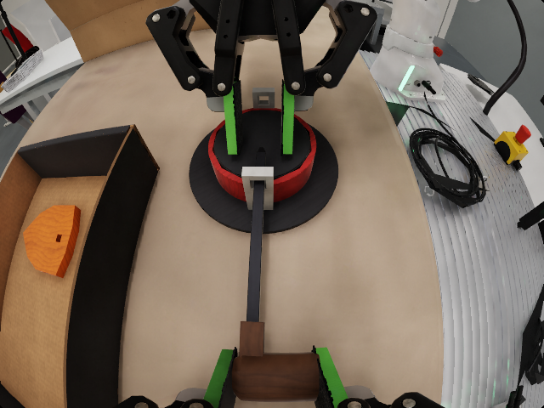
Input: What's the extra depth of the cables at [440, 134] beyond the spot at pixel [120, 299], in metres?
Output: 0.244 m
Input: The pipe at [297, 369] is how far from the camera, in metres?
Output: 0.082 m
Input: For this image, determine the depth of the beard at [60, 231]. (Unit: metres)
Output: 0.145 m
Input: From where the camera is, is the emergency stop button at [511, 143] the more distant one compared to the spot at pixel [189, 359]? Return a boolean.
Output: True
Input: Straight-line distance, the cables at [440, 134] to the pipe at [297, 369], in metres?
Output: 0.489 m
